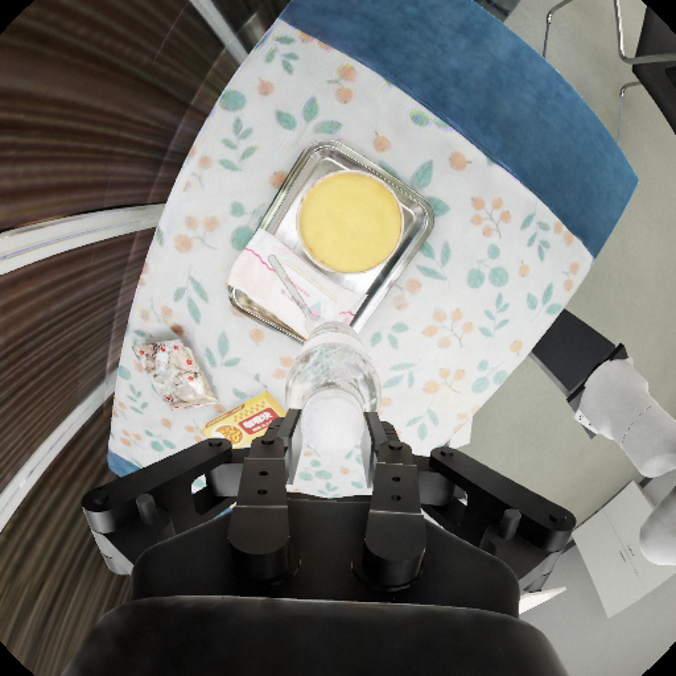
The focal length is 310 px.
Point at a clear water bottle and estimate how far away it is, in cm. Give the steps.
Pixel: (341, 362)
Edges: (293, 364), (376, 367)
Size in pixels = sqrt((376 - 293)^2 + (367 - 364)^2) = 83 px
Physical size: about 4.8 cm
Distance from the camera = focal length * physical size / size in pixels = 310 * 4.8 / 83 = 17.9 cm
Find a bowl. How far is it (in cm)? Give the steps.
Pixel: (346, 242)
Edges: (295, 223), (403, 223)
Size in pixels = 403 - 295 = 108 px
Physical size: about 11.8 cm
Distance from the camera = focal length * physical size / size in pixels = 310 * 11.8 / 108 = 33.9 cm
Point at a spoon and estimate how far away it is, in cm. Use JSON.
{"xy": [310, 321], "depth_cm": 38.3}
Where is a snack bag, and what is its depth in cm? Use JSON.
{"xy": [186, 388], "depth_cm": 44.5}
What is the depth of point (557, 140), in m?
0.305
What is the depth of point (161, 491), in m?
0.072
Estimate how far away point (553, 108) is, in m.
0.283
